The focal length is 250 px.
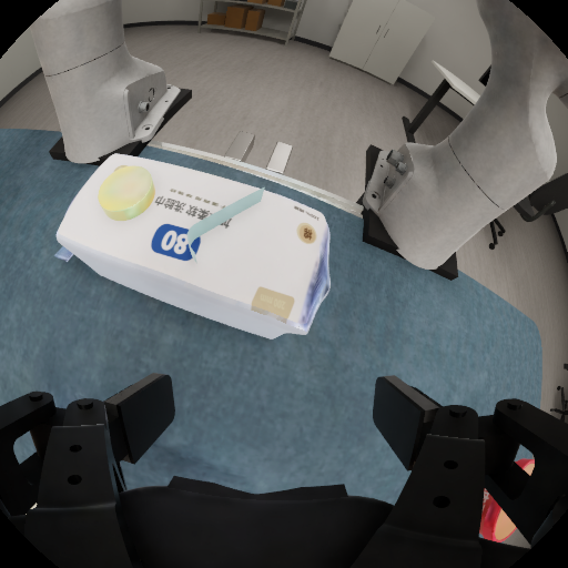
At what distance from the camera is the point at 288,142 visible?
4.552 ft

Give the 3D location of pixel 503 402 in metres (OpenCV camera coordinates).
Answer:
(0.063, 0.034, 0.046)

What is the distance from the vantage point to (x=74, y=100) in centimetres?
15.8

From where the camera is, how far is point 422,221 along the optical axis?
0.26m

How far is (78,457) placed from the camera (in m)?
0.02

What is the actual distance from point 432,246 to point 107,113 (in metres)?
0.44

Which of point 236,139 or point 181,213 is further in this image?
point 236,139

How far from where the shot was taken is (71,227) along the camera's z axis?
0.445 feet

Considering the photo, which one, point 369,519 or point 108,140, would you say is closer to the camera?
point 369,519

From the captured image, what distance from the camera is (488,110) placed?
134mm

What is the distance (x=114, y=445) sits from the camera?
50 mm

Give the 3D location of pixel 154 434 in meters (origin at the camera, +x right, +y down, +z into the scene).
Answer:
(-0.047, 0.055, 0.071)

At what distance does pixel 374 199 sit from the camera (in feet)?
1.03

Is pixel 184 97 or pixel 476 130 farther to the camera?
pixel 184 97

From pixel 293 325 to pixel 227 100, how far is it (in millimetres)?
1906

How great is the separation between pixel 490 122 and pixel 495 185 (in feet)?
0.20

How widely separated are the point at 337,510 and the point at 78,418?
0.201 ft
